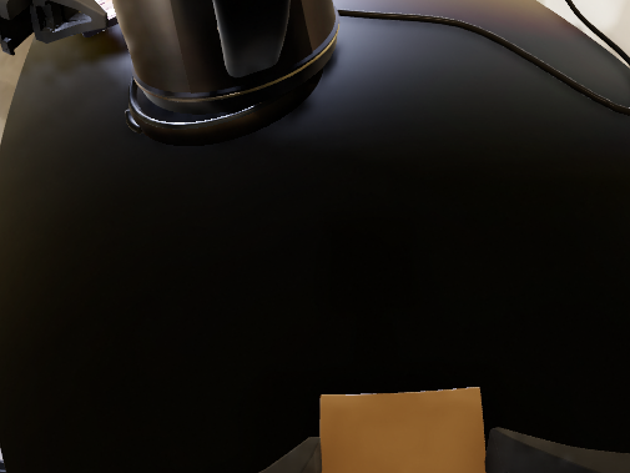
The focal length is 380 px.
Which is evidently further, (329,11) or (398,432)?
(329,11)

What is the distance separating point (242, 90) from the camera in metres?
0.206

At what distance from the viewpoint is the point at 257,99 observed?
8.52 inches

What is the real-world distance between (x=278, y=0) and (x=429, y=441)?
0.513ft

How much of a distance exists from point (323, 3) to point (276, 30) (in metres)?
0.083

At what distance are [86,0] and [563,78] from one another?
1.283ft

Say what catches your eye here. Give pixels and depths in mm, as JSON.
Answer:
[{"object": "small flat rectangular block", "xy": [363, 434], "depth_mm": 97}, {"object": "kettle", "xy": [263, 18], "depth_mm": 131}, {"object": "power cord", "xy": [532, 58], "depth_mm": 243}]

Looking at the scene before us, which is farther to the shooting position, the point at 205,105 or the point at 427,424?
the point at 205,105

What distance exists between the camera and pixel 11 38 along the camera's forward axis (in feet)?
0.776

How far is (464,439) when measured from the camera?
0.303 feet

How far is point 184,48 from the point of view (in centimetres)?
17.9

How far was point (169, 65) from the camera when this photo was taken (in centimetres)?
19.2

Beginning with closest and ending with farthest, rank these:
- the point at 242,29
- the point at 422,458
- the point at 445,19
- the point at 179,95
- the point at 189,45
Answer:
the point at 422,458
the point at 242,29
the point at 189,45
the point at 179,95
the point at 445,19

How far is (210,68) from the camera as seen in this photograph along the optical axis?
19.1cm

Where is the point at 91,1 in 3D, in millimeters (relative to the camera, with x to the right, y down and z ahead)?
(-192, -190, 236)

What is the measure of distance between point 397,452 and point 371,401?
0.017m

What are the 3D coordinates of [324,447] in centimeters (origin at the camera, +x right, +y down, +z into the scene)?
(0.2, 5.9, 9.6)

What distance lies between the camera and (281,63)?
0.667 ft
